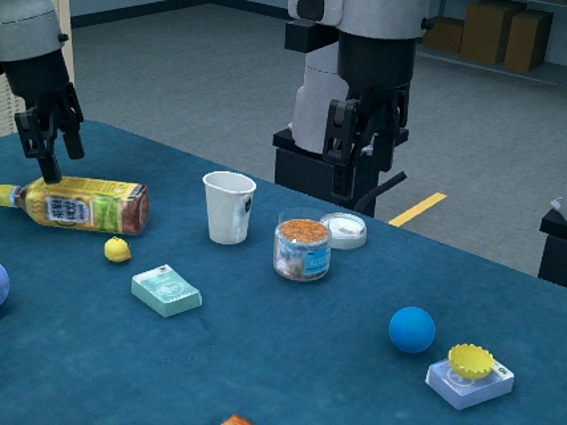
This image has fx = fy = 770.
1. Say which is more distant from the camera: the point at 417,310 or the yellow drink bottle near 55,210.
the yellow drink bottle near 55,210
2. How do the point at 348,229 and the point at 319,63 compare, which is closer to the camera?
the point at 348,229
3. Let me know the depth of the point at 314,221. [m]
approx. 1.010 m
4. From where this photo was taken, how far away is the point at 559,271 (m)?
approx. 1.143 m
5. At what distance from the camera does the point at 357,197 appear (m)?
approx. 1.403 m
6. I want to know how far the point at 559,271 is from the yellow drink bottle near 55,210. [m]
approx. 0.733 m
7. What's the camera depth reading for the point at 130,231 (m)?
approx. 1.056 m
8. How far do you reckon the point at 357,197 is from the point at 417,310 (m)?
approx. 0.574 m
